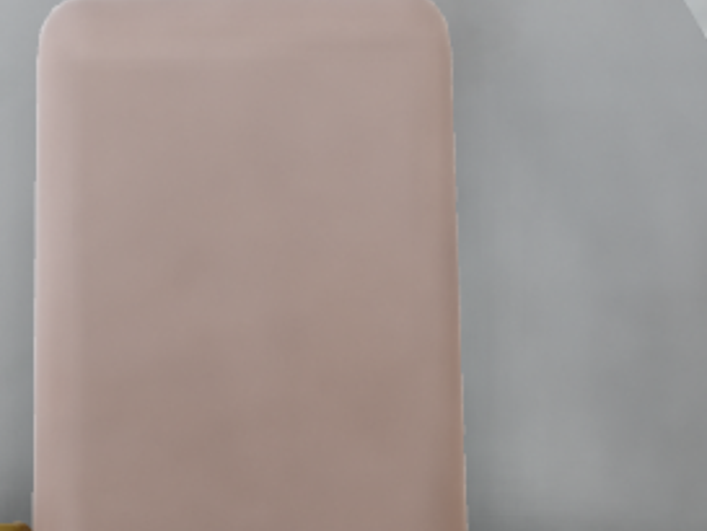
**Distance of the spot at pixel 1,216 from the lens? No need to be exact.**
~13 centimeters.

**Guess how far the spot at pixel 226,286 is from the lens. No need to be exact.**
~8 centimeters.

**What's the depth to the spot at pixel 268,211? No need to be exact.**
~8 centimeters.

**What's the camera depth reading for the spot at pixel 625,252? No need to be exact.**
~13 centimeters.

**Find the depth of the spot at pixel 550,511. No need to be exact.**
~12 centimeters.

